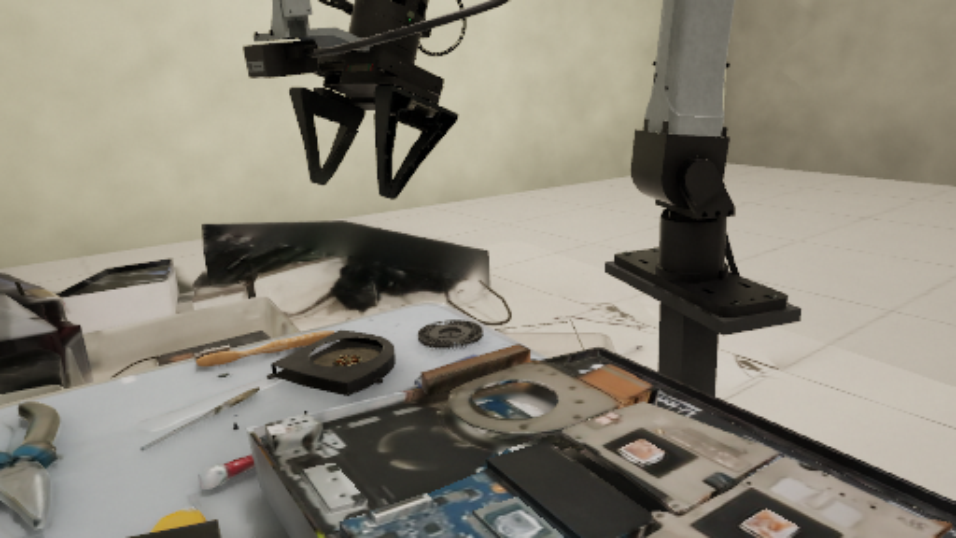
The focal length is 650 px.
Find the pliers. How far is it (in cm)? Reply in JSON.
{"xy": [25, 477], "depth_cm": 38.8}
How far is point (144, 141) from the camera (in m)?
2.144
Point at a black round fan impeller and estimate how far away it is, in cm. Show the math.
Pixel: (428, 333)
Edges: (418, 334), (483, 334)
Size in the image = 483 - 418 = 65 px
Actual size: about 5.9 cm
Depth = focal length * actual size / size in the image = 650 * 5.9 / 65 = 59.0 cm
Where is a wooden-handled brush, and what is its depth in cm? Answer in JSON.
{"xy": [221, 355], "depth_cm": 55.2}
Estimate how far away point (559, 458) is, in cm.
33.8
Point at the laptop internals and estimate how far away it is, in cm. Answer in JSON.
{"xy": [777, 505], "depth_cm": 28.1}
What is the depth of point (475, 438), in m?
0.376
